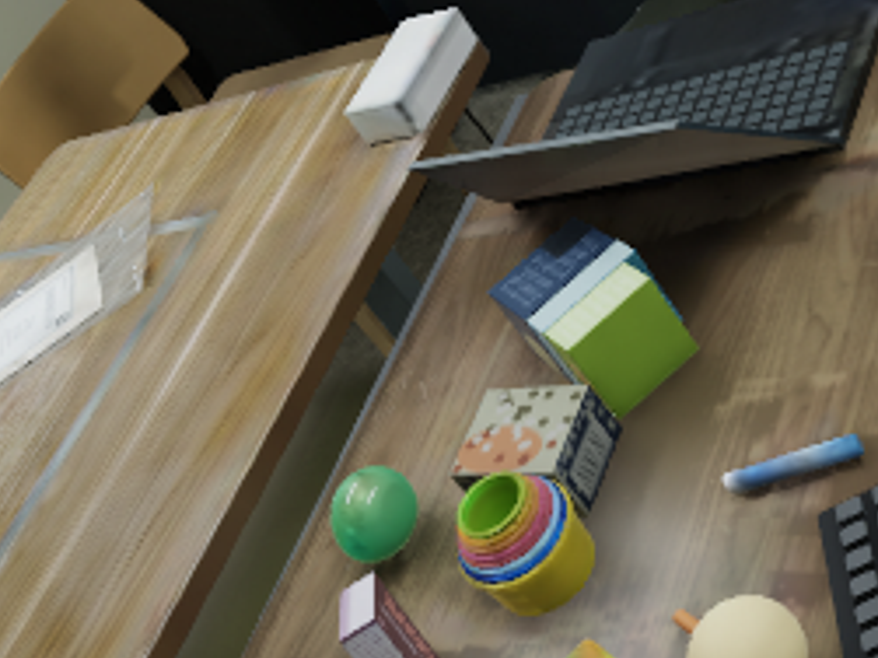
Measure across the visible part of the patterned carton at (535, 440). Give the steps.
True size ≈ 10.0 cm
Endpoints: (472, 427), (611, 457)
Size in pixels = √((611 - 472)² + (457 - 427)²) = 142 px
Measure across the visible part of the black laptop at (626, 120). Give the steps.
True size ≈ 36.7 cm
Endpoints: (428, 178), (877, 49)
Size in pixels = √((877 - 428)² + (178 - 49)²) = 467 px
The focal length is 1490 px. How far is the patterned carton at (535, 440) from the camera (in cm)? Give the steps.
Distance from the camera = focal length · true size / size in pixels = 1490 · 10.0 / 142 = 104.9 cm
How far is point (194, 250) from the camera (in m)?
1.534
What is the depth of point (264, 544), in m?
2.593
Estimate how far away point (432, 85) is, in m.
1.419
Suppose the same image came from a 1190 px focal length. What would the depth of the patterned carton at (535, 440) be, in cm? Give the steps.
Distance from the camera = focal length · true size / size in pixels = 1190 · 10.0 / 142 = 83.8 cm
